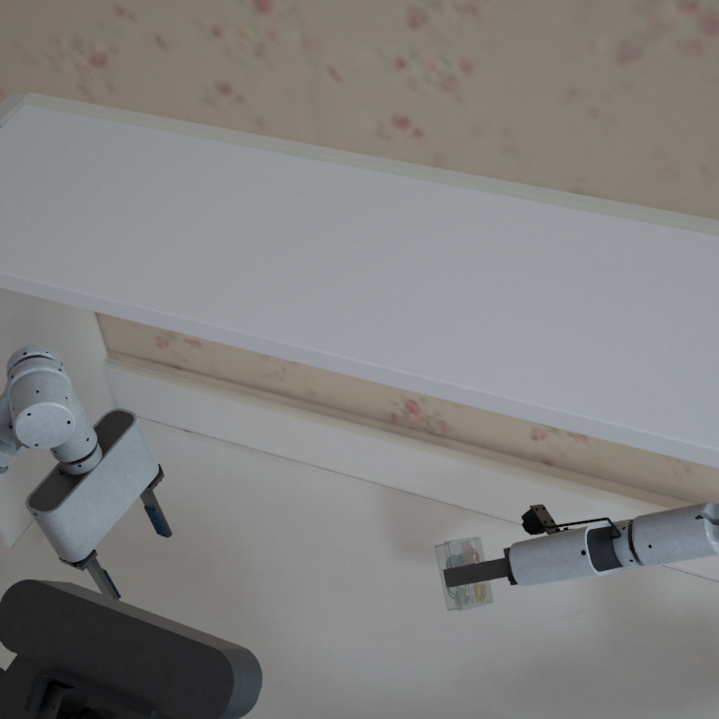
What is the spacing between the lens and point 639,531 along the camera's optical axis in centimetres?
117.5

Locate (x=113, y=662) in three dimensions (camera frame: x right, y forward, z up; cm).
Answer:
(-13.7, 66.9, -16.8)

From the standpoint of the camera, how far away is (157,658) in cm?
66.2

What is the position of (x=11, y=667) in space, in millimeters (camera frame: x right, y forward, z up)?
(-247, 857, -219)

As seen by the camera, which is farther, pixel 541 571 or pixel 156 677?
pixel 541 571

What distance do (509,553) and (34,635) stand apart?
24.10 inches

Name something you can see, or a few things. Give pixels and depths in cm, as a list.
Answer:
- small clear plastic box (440,556): 130.3 cm

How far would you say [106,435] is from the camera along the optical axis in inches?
53.87

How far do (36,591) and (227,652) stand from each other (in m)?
0.123

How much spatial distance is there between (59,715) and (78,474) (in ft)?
2.190

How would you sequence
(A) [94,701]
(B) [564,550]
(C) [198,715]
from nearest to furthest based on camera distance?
(C) [198,715], (A) [94,701], (B) [564,550]

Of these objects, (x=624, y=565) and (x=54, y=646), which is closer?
(x=54, y=646)

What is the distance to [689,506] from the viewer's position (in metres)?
1.161

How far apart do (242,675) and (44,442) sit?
60.2cm

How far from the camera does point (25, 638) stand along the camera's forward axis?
68.9 cm

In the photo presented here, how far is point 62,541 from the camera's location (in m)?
1.327

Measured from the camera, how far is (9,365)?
4.065 feet

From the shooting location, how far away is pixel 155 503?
1458 millimetres
